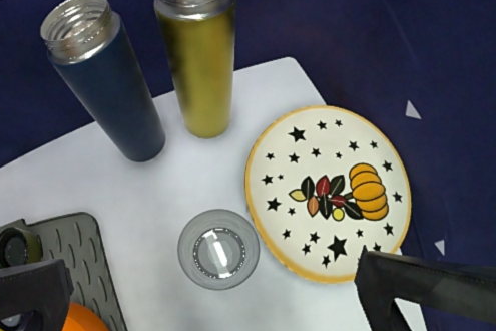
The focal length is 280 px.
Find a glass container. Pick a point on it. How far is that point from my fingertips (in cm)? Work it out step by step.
Where the fingertips would meet: pixel (217, 281), depth ≈ 7.6 cm
Glass container: pixel (217, 246), depth ≈ 30.4 cm
Forward = object depth - fingertip depth = 30.4 - 7.6 = 22.8 cm
Right of the fingertips ≈ 0.8 cm
Down from the fingertips ≈ 4.6 cm
Distance = √(forward² + right² + down²) = √(22.8² + 0.8² + 4.6²) = 23.3 cm
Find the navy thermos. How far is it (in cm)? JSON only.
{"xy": [107, 70], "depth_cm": 18.6}
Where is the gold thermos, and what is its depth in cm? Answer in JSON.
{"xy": [191, 58], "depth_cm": 21.0}
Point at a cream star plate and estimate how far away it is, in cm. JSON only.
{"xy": [304, 202], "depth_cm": 31.7}
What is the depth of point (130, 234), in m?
0.32
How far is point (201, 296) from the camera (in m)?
0.29
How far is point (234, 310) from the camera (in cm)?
28.7
